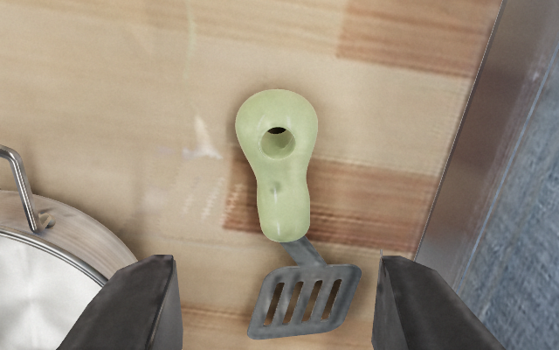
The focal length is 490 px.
measured fingertip distance to the point at (265, 192):
37 millimetres.
TCP correction for the point at (278, 115):
1 millimetre to the left, 30 millimetres up.
TCP correction for the point at (12, 219):
72 millimetres to the left, 3 millimetres up.
camera range to the point at (12, 219):
132 millimetres.
gripper approach offset of the point at (278, 115):
33 millimetres.
